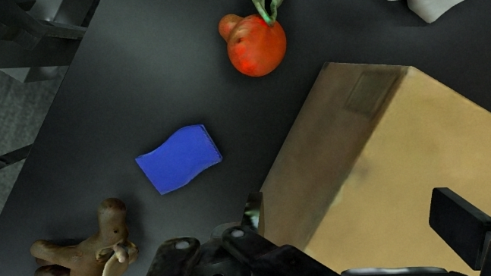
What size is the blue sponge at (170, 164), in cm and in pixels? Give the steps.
Real size ≈ 11.7 cm
Edges: (148, 179), (211, 138)
Size in pixels = √((211 - 148)² + (179 - 138)²) = 75 px
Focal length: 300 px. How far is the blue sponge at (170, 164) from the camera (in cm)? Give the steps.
Distance from the camera = focal length · real size / size in pixels = 300 · 11.7 / 75 = 46.8 cm
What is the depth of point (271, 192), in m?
0.42
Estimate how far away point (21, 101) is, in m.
1.14
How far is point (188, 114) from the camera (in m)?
0.46
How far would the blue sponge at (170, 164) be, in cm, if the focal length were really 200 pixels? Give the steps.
Distance from the camera = focal length · real size / size in pixels = 200 · 11.7 / 75 = 31.2 cm
